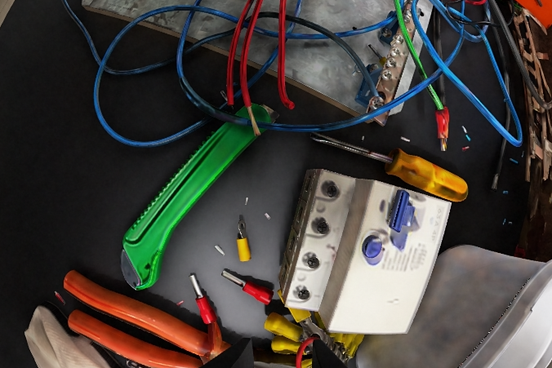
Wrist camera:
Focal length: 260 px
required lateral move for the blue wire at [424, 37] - right
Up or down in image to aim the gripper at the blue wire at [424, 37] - up
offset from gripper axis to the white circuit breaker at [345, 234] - 1.1 inches right, then 1.3 inches up
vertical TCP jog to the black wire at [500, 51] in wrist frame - 7.5 inches up
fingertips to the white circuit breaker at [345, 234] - 2.5 inches
